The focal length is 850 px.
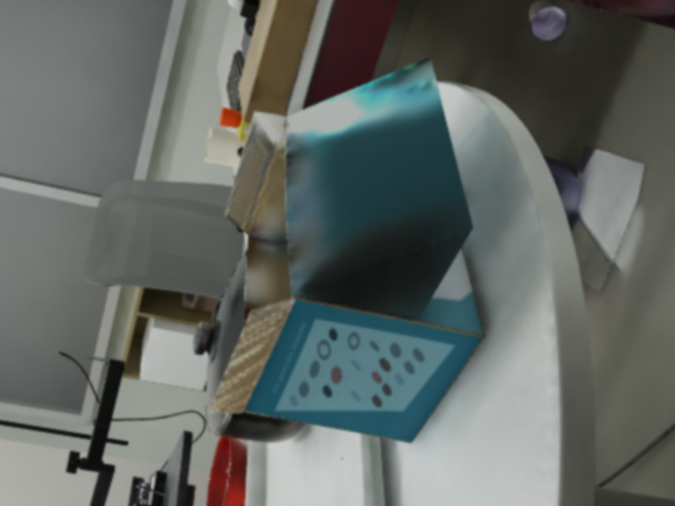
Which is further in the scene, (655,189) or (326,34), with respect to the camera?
(655,189)

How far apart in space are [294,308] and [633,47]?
156.0 centimetres

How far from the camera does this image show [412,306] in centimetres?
66.0

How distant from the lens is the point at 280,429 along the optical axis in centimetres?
107.0

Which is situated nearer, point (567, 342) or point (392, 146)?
point (567, 342)

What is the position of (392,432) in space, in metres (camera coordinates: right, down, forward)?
(0.049, 0.162, 0.773)

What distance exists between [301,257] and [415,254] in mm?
96

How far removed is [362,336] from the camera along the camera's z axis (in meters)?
0.681

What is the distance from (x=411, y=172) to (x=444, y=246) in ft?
0.276

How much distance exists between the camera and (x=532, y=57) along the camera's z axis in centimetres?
242.4

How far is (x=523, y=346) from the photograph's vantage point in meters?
0.632

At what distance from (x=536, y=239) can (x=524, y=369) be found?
97mm

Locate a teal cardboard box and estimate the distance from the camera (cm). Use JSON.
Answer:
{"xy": [319, 270], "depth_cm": 64.6}

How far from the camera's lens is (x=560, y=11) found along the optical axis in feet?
7.463

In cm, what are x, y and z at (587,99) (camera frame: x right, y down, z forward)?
(60.3, -37.4, 209.6)

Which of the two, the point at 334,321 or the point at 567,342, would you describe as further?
the point at 334,321

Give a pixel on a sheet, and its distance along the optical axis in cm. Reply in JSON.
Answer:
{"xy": [601, 238], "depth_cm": 191.8}

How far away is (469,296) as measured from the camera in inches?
28.17

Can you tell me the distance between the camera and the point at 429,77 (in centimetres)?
74.7
